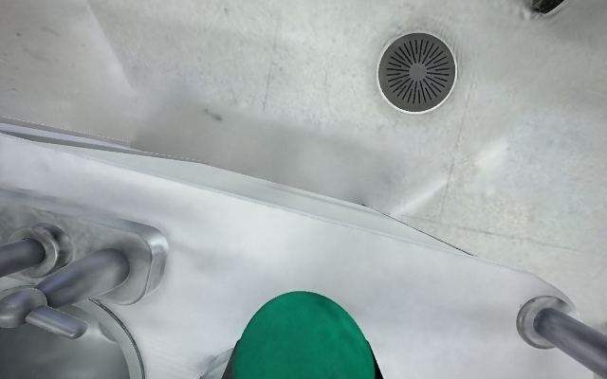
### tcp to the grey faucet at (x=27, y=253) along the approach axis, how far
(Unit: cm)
2.3 cm

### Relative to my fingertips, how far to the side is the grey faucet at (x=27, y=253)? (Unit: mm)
left 180 mm

